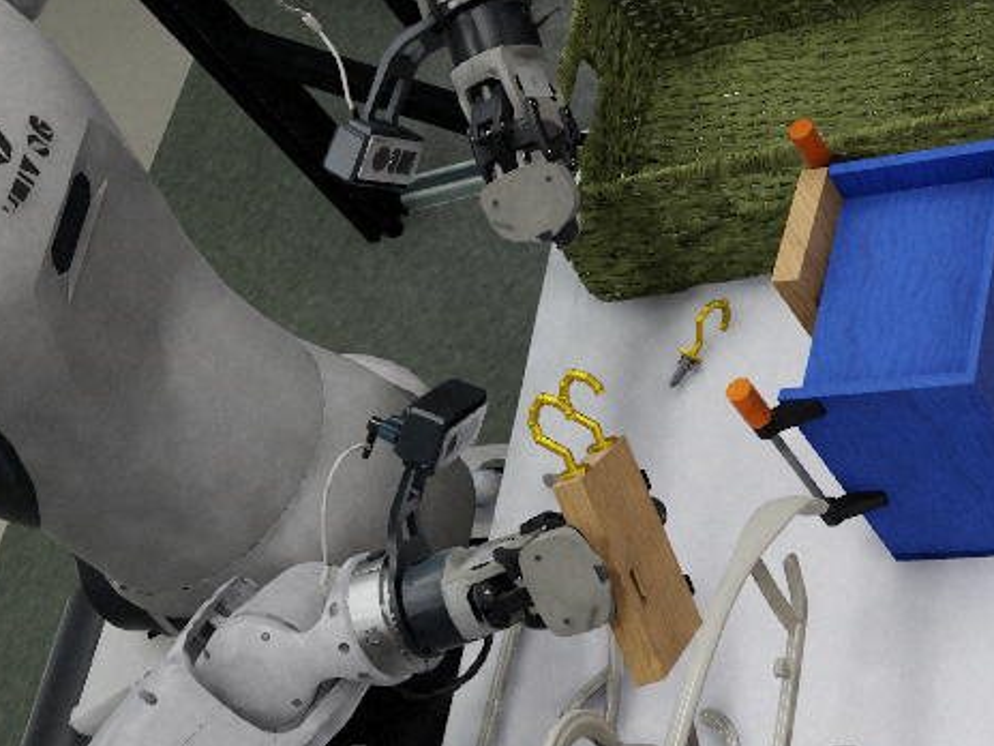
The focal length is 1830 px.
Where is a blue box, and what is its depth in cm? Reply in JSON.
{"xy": [945, 249], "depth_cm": 104.7}
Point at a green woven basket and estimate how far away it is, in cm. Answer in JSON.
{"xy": [738, 247], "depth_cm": 130.7}
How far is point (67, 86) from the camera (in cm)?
111.5
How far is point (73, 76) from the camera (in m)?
1.136
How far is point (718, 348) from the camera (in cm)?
131.3
